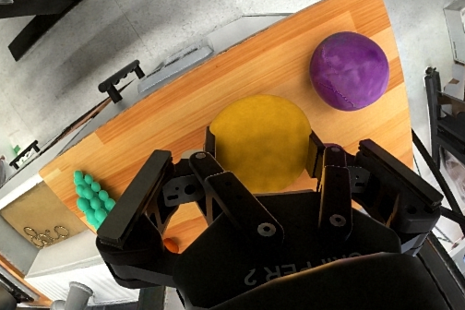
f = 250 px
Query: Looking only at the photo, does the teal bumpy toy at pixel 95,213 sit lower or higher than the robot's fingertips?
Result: In the photo, the teal bumpy toy at pixel 95,213 appears lower than the robot's fingertips.
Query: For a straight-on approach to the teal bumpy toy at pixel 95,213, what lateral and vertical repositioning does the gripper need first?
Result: Relative to where the gripper currently aims, the teal bumpy toy at pixel 95,213 lies 14.4 centimetres left and 9.0 centimetres down.
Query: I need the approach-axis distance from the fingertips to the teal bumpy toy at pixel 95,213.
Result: The axial distance from the jaws to the teal bumpy toy at pixel 95,213 is 0.5 centimetres.
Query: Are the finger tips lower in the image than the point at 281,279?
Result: No.
